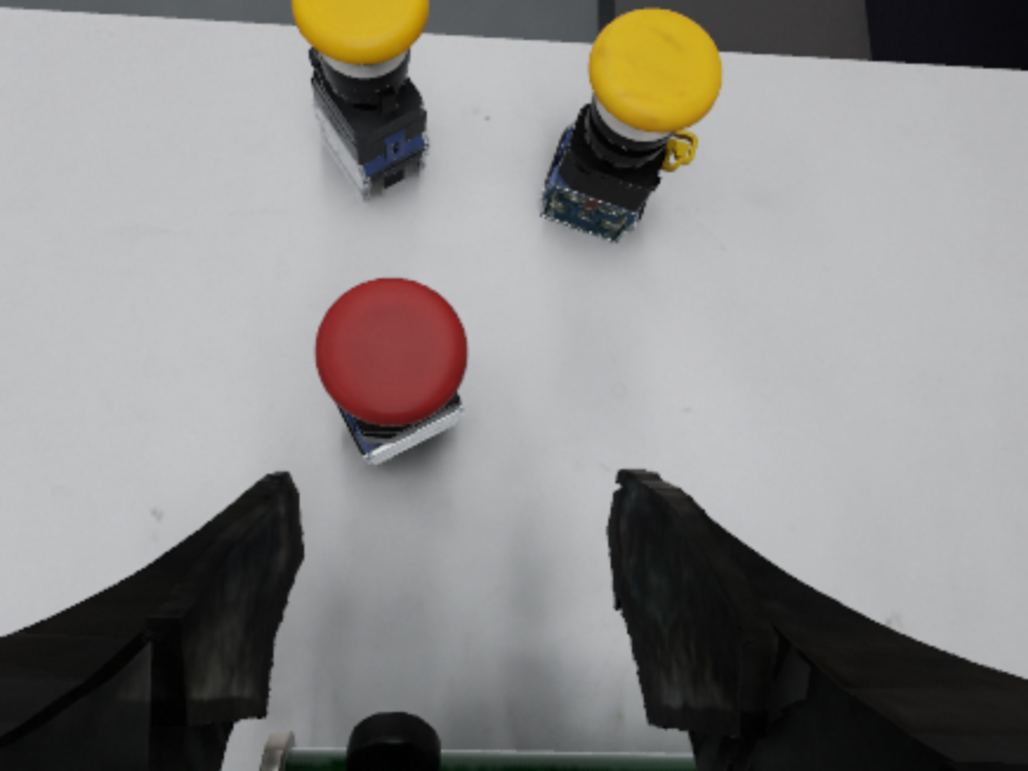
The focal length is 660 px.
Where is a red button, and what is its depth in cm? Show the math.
Position in the image: (383, 359)
Endpoints: (328, 395), (461, 324)
Apparent size = √((461 − 328)² + (395 − 324)²) = 151 px
True size ≈ 3.6 cm
Depth = focal length × true size / apparent size = 660 × 3.6 / 151 = 15.7 cm
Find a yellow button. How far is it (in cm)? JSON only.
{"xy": [354, 3], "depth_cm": 17.5}
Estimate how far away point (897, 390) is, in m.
0.24
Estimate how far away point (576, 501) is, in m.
0.23
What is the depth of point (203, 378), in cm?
22.9
